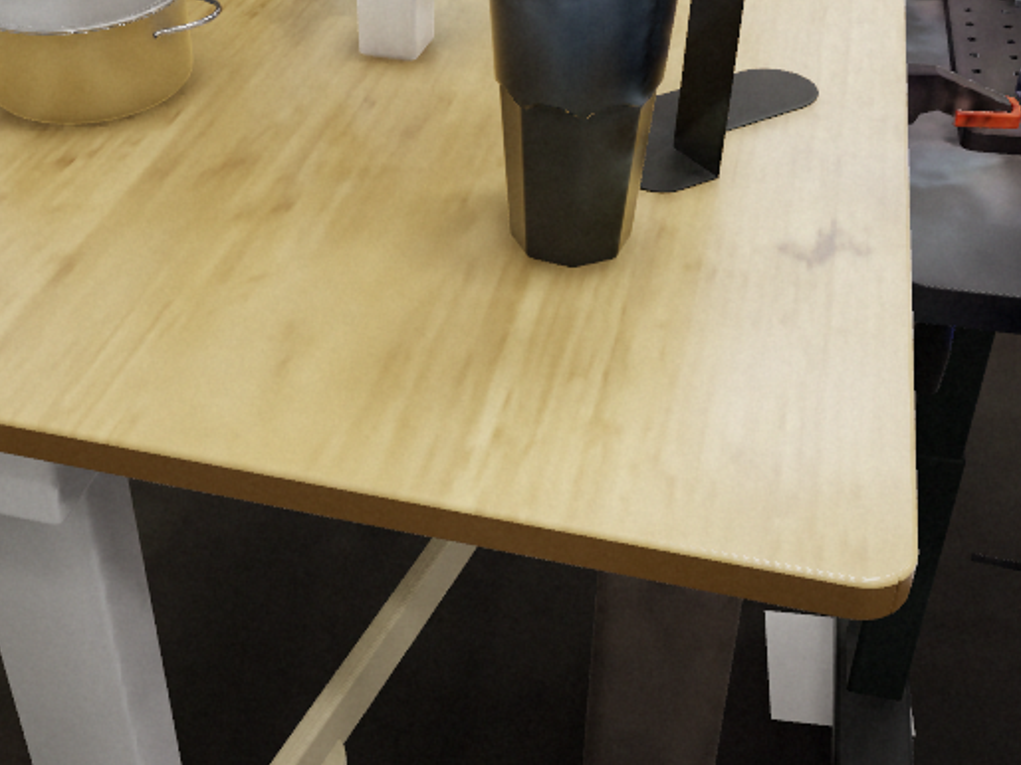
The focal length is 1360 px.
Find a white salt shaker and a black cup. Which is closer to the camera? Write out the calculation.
White salt shaker: at (407, 18), depth ≈ 75.0 cm
Black cup: at (564, 68), depth ≈ 52.8 cm
Depths: 52.8 < 75.0
Closer to the camera: black cup
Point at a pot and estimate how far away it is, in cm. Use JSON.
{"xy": [141, 72], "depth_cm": 71.3}
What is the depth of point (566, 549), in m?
0.470
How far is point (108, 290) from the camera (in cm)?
59.3
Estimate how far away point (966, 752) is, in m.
1.333
